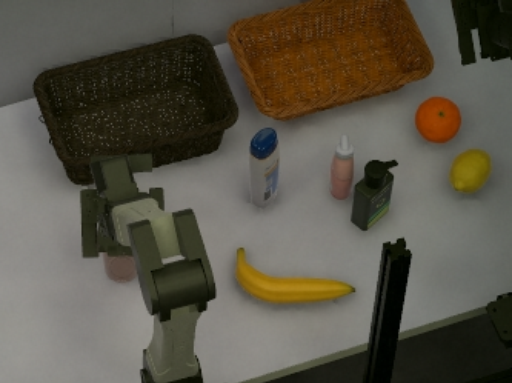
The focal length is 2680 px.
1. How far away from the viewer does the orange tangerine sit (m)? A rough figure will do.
roughly 4.2 m
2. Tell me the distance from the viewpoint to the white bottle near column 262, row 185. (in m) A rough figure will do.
roughly 4.1 m
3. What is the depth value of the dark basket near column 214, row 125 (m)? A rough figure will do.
roughly 4.1 m
